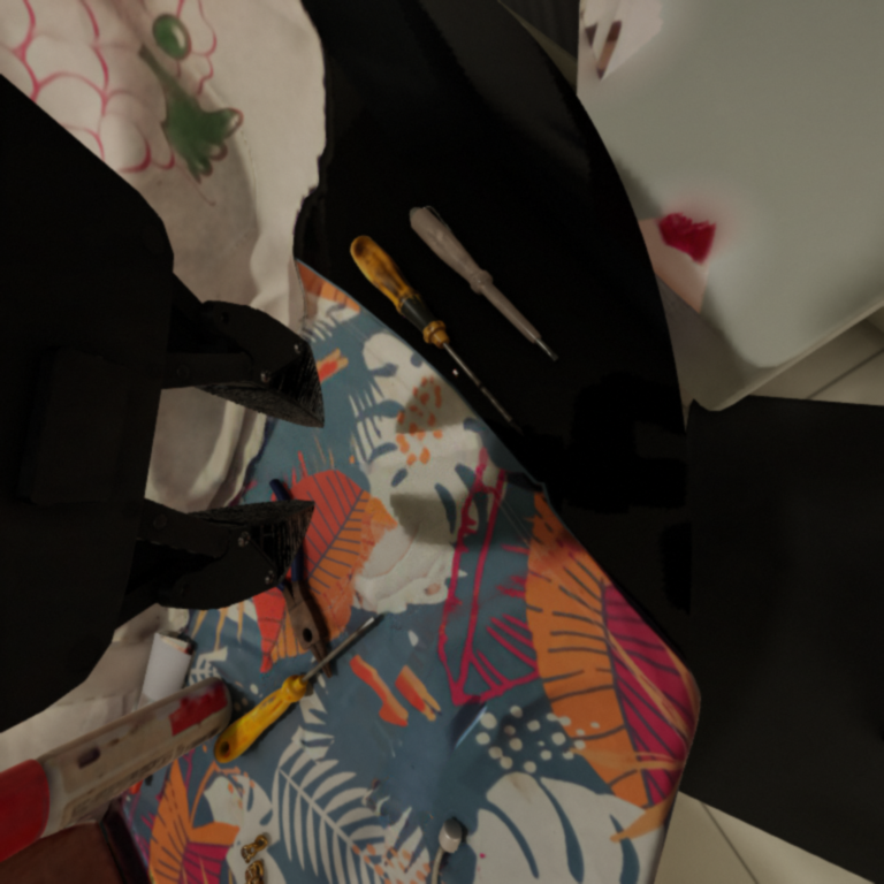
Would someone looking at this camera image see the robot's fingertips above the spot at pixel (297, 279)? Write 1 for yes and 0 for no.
0.
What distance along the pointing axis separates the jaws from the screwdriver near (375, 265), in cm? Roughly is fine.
3 centimetres or so.
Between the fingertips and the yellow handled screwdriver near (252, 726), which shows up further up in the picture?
The fingertips are further up in the picture.
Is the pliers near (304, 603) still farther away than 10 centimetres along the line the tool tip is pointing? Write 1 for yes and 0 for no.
0
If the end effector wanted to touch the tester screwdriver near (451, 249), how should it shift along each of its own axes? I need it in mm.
Measured from the fingertips in the gripper's frame, the tester screwdriver near (451, 249) lies 70 millimetres right, 124 millimetres up and 21 millimetres forward.
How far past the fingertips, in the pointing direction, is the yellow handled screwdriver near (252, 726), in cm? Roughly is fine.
7 centimetres more.
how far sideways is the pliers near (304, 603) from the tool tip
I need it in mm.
28 millimetres left, approximately.
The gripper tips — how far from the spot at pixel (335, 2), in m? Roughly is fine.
I estimate 0.37 metres.
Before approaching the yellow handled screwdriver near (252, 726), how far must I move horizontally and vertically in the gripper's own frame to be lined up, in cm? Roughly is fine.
The in-plane displacement from the gripper axis to the yellow handled screwdriver near (252, 726) amounts to 6 centimetres left and 17 centimetres down.
